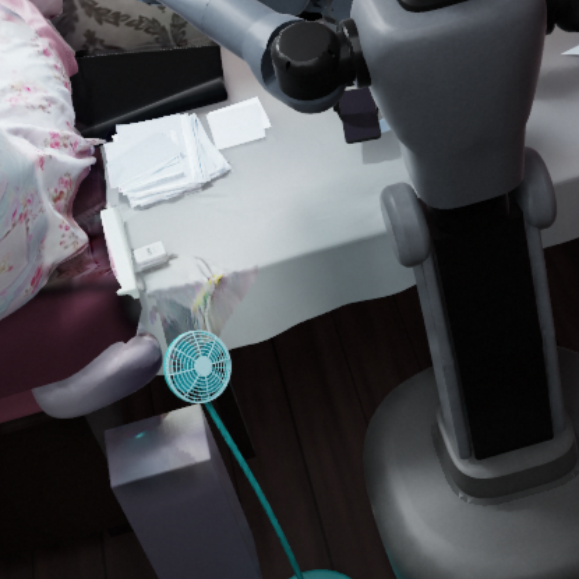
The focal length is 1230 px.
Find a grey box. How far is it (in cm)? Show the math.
Location: (162, 483)
Edge pixels: (133, 530), (234, 490)
Size in pixels = √((234 − 133)² + (530 − 490)²) = 109 px
Actual size ≈ 21.9 cm
Depth = focal length × actual size / size in pixels = 1230 × 21.9 / 109 = 247.1 cm
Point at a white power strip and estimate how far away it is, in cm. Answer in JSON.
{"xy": [108, 221], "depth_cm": 233.5}
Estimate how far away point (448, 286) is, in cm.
205.6
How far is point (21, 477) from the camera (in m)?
2.473
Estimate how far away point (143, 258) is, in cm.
226.3
